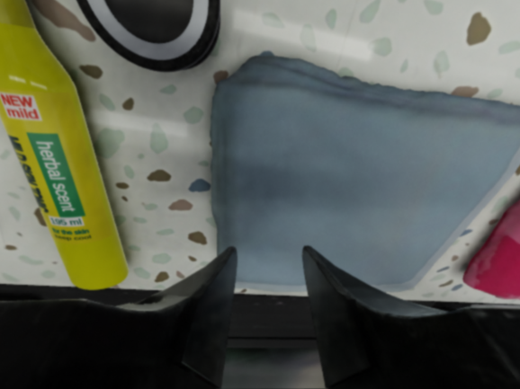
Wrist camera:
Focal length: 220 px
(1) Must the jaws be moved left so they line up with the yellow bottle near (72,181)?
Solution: Yes.
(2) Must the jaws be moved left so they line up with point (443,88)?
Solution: No.
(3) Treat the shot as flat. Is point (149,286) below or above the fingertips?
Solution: Below.
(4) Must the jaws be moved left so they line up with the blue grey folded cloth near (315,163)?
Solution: No.
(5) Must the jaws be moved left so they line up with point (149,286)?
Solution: Yes.
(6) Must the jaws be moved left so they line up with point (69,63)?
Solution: Yes.
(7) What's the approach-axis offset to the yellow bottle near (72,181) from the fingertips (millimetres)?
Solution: Approximately 30 millimetres.
